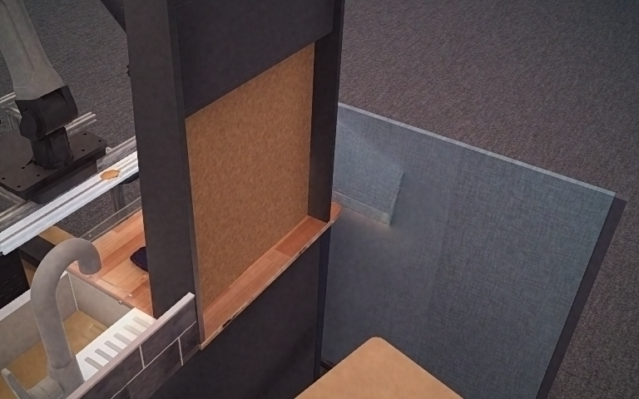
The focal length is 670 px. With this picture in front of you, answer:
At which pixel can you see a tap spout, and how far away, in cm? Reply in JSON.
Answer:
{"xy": [63, 353], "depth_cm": 79.2}

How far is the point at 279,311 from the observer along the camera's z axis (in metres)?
1.144

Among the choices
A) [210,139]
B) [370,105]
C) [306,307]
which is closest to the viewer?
[210,139]

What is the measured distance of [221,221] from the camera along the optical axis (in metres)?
0.939

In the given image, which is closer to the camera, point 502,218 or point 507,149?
point 502,218

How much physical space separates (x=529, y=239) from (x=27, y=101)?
864 millimetres

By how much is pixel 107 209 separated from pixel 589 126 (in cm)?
175.7

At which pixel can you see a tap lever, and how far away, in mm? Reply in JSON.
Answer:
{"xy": [33, 392], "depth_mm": 791}

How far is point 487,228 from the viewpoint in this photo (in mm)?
1161

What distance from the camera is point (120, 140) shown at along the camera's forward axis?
2.301 metres

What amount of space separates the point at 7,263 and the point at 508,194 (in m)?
0.937

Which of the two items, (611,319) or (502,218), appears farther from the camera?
(611,319)

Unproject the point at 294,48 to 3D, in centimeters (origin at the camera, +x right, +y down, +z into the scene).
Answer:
(-3.3, -20.0, 88.4)

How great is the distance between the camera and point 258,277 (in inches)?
41.16

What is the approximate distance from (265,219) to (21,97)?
45.4cm

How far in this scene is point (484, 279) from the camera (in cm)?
122.0

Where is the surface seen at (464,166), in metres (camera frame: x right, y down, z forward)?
(0.245, -0.055, 1.124)

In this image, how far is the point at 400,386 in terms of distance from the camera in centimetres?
65.8

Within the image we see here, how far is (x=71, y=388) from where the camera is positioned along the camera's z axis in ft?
2.693
